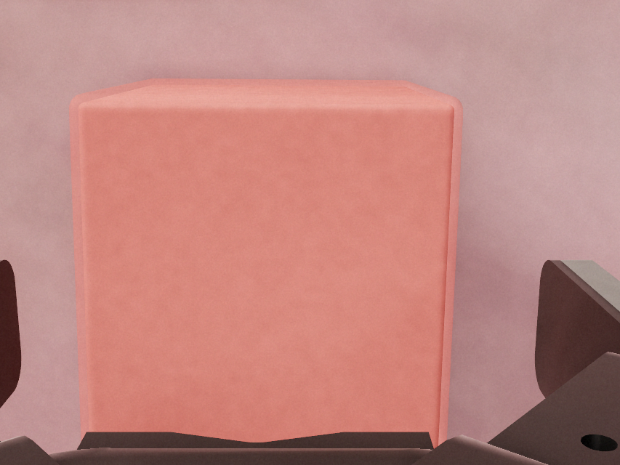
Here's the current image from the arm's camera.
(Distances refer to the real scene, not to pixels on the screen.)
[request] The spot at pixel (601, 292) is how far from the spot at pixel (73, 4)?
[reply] 153 mm
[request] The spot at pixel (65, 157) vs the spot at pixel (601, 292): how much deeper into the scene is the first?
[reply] 104 mm
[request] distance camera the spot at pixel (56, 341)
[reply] 228 mm
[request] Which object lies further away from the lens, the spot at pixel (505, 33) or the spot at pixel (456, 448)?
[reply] the spot at pixel (505, 33)
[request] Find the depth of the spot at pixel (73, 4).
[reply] 207 mm
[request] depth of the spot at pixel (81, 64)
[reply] 211 mm
